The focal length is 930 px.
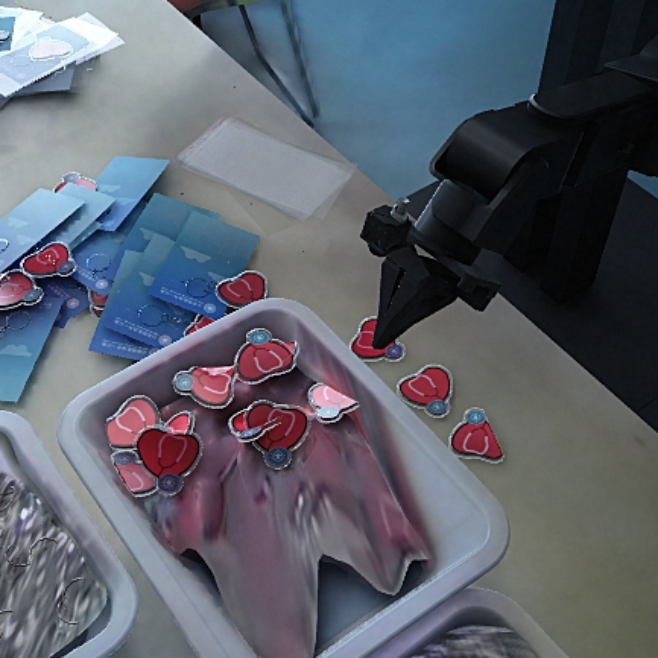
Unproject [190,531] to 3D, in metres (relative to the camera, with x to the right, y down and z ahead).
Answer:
(-0.111, 0.163, 0.746)

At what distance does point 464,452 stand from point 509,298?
812mm

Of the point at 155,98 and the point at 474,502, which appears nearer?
the point at 474,502

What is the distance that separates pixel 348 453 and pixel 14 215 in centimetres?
51.1

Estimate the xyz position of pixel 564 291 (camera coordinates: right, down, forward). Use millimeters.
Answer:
(399, -64, 1586)

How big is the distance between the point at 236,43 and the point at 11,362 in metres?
1.842

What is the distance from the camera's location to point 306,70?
2.285m

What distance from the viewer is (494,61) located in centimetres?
250.2

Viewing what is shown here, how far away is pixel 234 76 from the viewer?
1.228 meters

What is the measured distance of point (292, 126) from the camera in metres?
1.160

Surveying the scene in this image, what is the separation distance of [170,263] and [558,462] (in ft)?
1.447

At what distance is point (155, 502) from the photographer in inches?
29.73

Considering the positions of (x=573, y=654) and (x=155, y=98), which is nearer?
(x=573, y=654)

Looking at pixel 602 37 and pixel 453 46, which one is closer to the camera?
pixel 602 37

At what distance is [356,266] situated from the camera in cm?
100.7

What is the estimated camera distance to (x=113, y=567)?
27.32 inches

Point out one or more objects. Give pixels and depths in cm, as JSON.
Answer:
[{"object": "loose red heart", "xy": [249, 359], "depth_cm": 83.1}]

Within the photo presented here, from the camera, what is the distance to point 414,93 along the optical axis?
2.415 m
